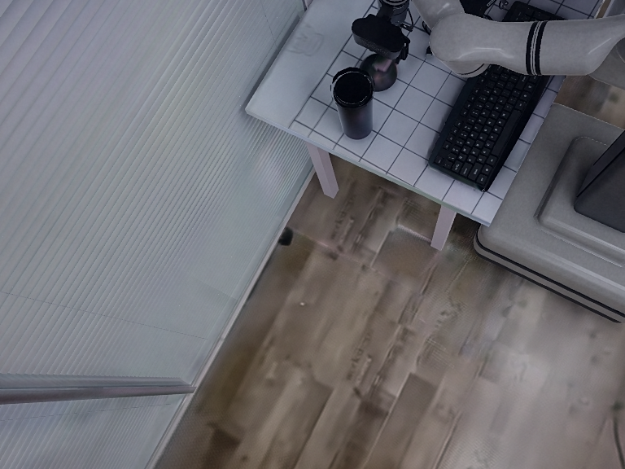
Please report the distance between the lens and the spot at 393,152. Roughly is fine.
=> 1.2 m
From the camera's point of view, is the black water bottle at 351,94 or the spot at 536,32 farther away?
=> the black water bottle at 351,94
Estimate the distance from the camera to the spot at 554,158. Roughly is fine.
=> 1.6 m
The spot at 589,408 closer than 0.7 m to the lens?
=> no
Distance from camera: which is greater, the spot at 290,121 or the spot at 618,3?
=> the spot at 290,121
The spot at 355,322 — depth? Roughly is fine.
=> 1.9 m
